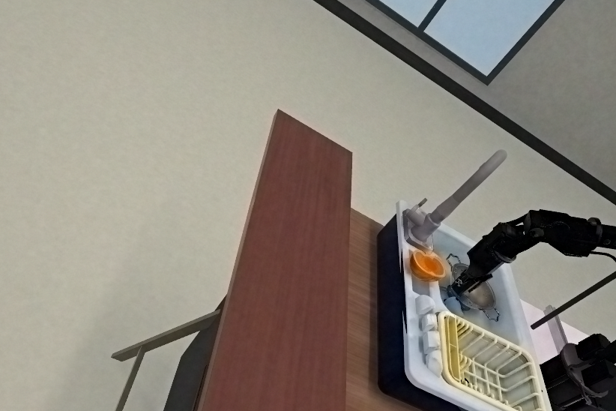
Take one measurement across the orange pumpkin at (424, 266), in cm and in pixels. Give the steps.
True span: about 5.8 cm
Edges: (409, 260), (444, 275)
Span in the image = sqrt((444 - 409)^2 + (275 - 260)^2) = 38 px
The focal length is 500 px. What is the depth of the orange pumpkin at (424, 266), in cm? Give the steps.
Distance from the camera = focal length * true span / span in the image = 500 * 5.8 / 38 = 76.3 cm
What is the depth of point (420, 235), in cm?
81.7
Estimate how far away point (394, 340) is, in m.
0.70
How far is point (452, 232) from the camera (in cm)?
92.2
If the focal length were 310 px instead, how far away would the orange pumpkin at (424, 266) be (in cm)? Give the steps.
Distance from the camera = focal length * true span / span in the image = 310 * 5.8 / 38 = 47.3 cm
